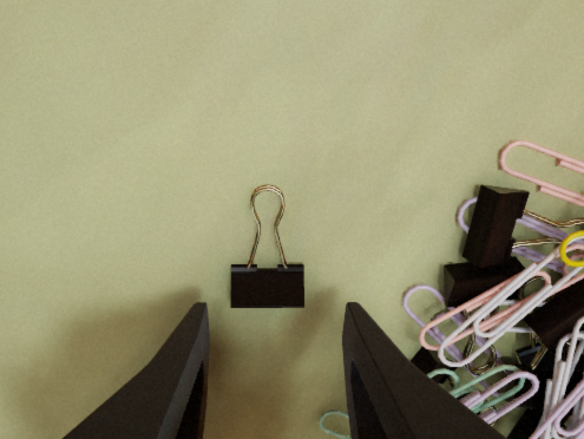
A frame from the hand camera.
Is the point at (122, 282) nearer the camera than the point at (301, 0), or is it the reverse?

The point at (301, 0)

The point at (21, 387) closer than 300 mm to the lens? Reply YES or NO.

YES

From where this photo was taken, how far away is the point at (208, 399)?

166 mm

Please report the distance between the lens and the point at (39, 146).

139 mm

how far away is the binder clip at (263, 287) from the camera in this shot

149 mm

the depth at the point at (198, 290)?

154 mm

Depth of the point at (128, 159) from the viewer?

141 mm

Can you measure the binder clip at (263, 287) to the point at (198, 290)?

19 mm

